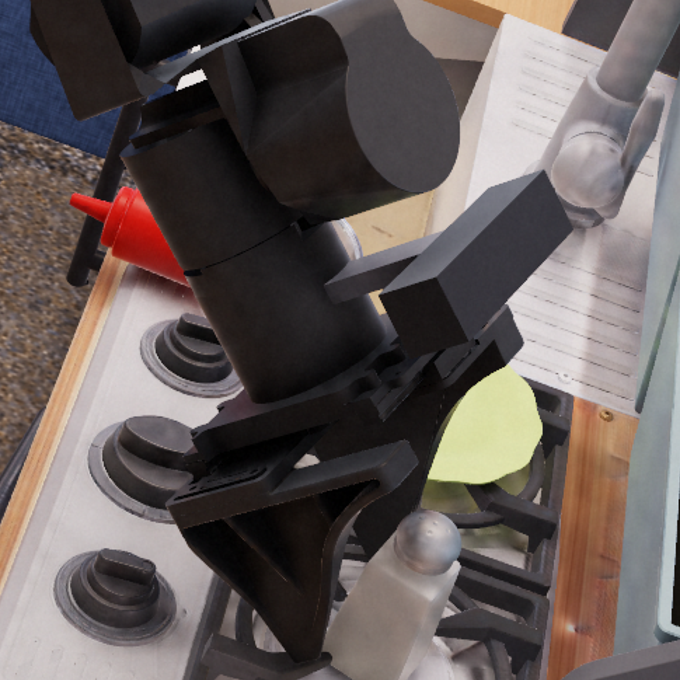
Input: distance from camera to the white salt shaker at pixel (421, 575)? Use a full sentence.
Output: The camera depth at the white salt shaker at pixel (421, 575) is 950mm.
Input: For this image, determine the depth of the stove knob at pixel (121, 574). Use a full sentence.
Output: The distance between the camera and the stove knob at pixel (121, 574) comes out to 972mm.
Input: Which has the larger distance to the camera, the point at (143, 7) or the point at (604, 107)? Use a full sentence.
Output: Between the point at (143, 7) and the point at (604, 107), the more distant from the lens is the point at (604, 107).
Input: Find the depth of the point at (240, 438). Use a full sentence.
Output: The camera sees the point at (240, 438) at a depth of 917mm.
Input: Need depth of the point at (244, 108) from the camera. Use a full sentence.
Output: Measured from the camera, the point at (244, 108) is 862mm away.
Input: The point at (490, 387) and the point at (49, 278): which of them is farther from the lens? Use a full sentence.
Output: Looking at the point at (490, 387) and the point at (49, 278), the one further back is the point at (49, 278).
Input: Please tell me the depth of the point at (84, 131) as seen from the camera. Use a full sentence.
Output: In this image, the depth of the point at (84, 131) is roughly 2058mm.
